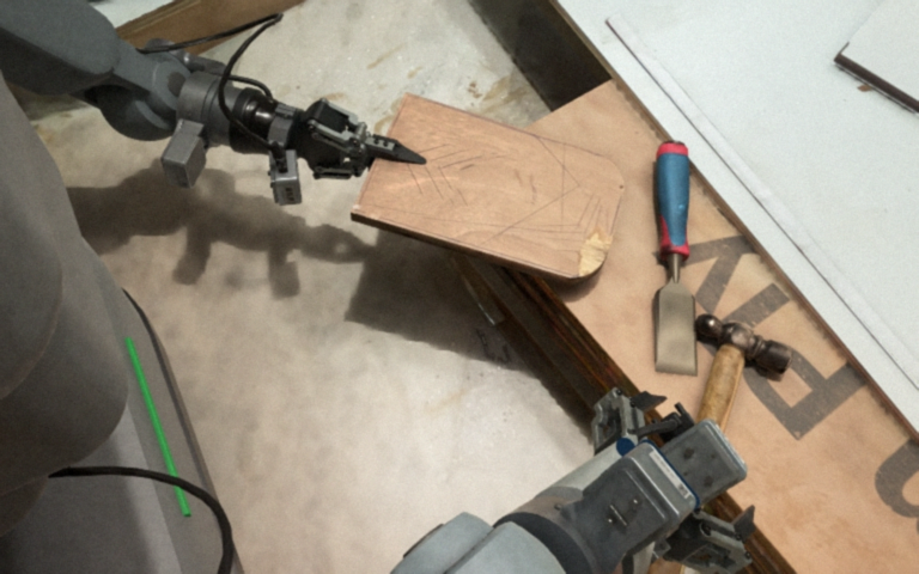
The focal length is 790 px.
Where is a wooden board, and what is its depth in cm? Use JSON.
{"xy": [460, 209], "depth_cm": 78.6}
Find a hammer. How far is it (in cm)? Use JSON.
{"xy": [742, 342], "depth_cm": 74.6}
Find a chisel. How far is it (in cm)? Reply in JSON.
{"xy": [673, 349], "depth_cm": 76.0}
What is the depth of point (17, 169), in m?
0.230
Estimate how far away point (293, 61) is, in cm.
108.4
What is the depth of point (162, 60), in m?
0.801
